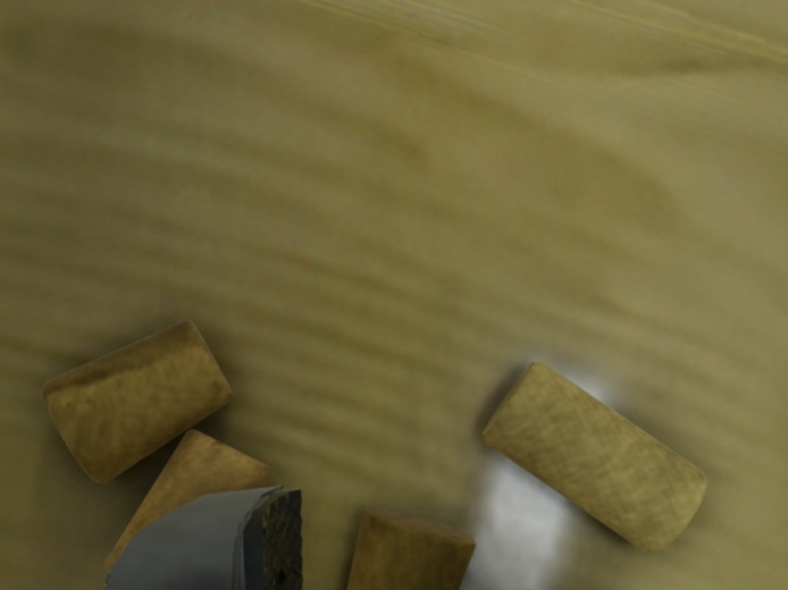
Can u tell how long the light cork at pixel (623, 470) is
4.1 centimeters

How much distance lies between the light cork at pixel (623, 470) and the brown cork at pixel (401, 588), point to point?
4.6 centimeters

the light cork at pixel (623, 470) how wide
1.9 centimeters

